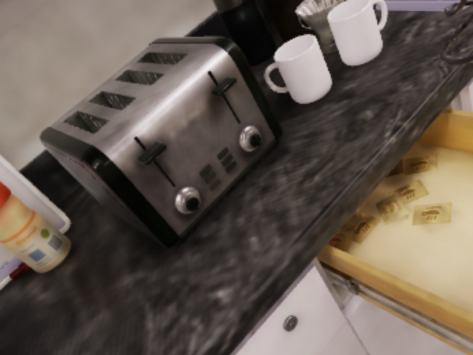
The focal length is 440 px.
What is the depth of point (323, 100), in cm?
77.7
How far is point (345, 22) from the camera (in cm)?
74.5
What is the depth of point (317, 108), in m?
0.767
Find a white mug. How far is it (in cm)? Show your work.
Position in the image: (308, 66)
Opposite edges: (284, 43), (307, 103)
Apparent size = √((307 − 284)² + (103 − 43)²) = 64 px
Actual size ≈ 11.2 cm
Distance = focal length × actual size / apparent size = 440 × 11.2 / 64 = 77.0 cm
